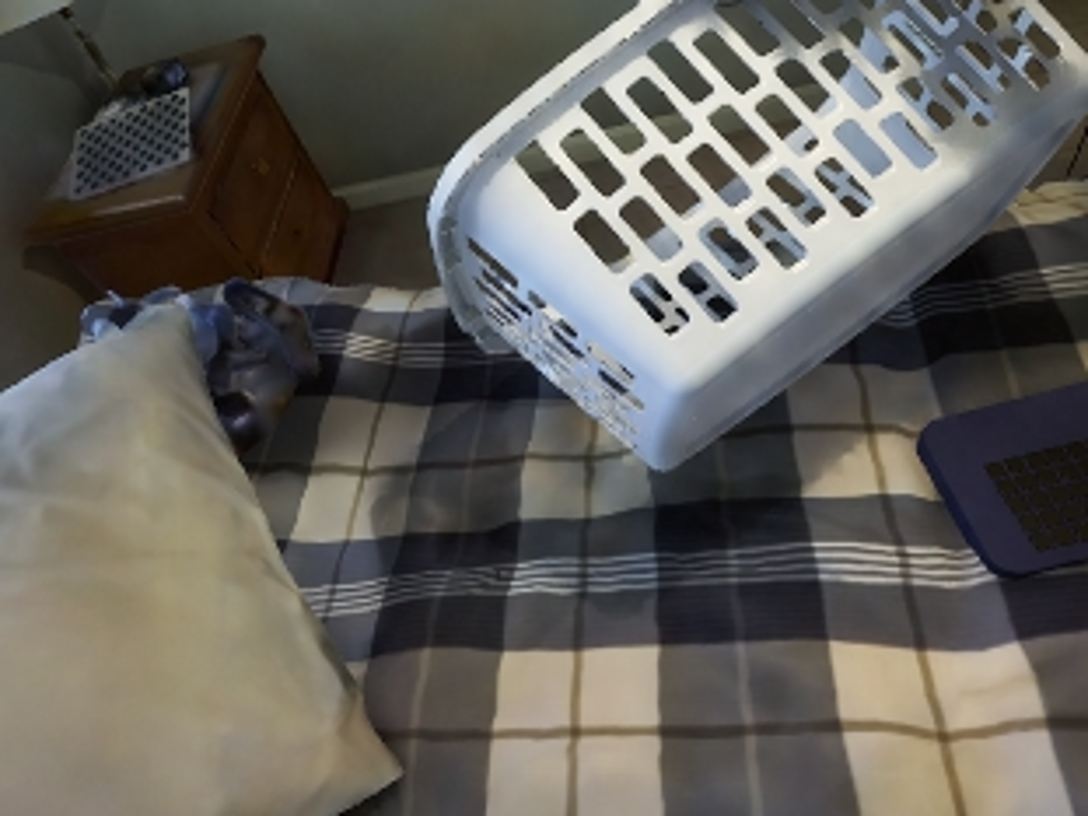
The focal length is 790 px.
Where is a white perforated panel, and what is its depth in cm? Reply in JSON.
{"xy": [131, 138], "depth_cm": 179.3}
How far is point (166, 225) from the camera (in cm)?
175.1
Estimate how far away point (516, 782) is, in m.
0.705
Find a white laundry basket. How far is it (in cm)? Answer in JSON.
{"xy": [823, 292], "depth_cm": 58.7}
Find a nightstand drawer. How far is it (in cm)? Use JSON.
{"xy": [260, 159], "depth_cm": 197.0}
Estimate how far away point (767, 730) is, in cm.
68.3
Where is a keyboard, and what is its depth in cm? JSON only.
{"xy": [1082, 471], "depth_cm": 74.4}
